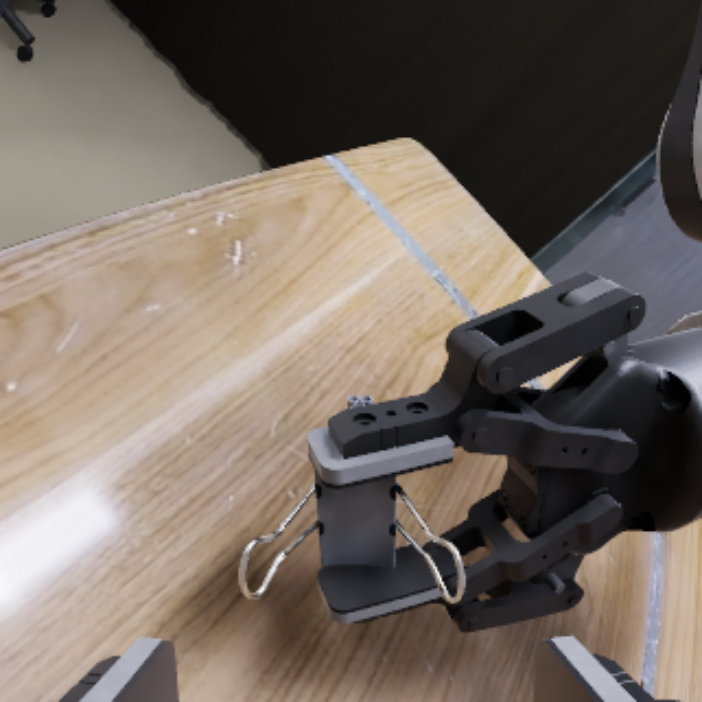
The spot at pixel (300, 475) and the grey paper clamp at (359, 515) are 0.110 m apart.
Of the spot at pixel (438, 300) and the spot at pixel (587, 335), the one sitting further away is the spot at pixel (438, 300).
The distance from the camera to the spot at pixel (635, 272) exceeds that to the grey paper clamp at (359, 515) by 1.628 m.
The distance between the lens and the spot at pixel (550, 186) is 1.790 m.
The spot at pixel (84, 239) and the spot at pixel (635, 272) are 1.853 m apart.
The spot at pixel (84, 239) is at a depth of 0.297 m.
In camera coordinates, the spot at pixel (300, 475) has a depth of 0.303 m.
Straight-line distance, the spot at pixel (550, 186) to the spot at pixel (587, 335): 1.771 m.
